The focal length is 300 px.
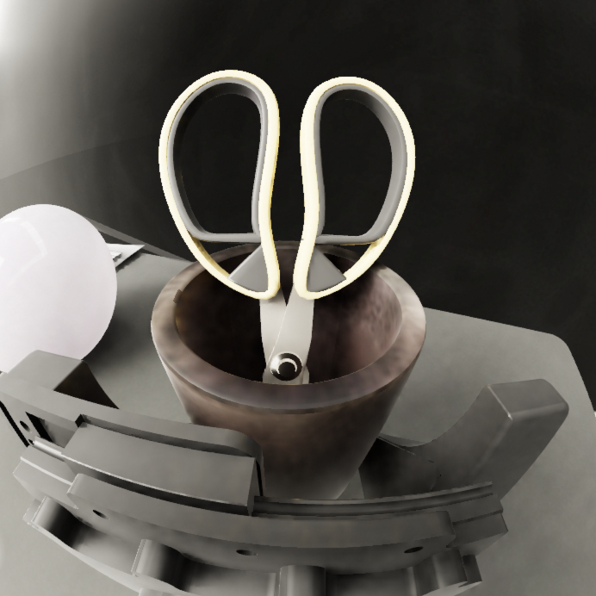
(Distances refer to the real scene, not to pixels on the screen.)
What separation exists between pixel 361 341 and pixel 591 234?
728 mm

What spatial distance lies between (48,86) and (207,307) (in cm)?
150.9

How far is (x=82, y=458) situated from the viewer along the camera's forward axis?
0.030 m

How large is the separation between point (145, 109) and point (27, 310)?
0.789m

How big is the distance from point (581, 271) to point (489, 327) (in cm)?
49.0

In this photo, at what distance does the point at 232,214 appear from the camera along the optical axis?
0.757m

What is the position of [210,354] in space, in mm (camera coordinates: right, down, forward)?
(-34, 22, 112)

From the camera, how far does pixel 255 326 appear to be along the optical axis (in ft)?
0.424

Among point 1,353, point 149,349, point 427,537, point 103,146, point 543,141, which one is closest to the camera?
point 427,537

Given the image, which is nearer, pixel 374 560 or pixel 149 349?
pixel 374 560

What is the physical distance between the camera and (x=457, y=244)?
585mm

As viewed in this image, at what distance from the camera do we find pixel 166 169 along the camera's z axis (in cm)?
8.3

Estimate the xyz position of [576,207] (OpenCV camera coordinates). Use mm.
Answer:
(602, -194, 420)

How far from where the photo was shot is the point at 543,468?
15.1cm

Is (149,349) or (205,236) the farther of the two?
(149,349)

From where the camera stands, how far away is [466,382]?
237mm

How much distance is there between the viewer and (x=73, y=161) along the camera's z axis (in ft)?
2.875

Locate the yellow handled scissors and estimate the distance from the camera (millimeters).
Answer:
(286, 347), 102 millimeters
